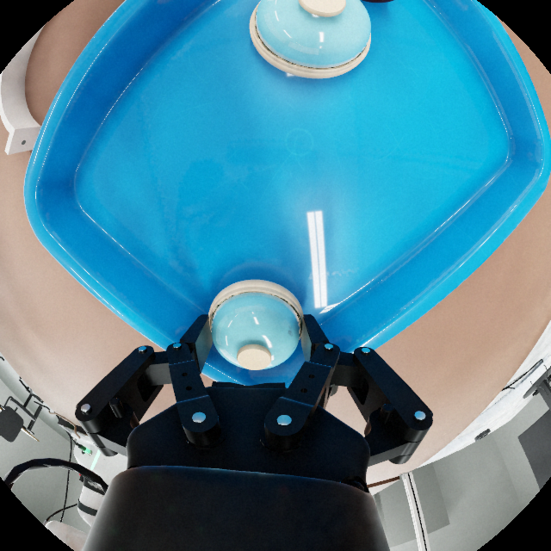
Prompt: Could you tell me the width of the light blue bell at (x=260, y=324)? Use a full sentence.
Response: The light blue bell at (x=260, y=324) measures 0.060 metres across.

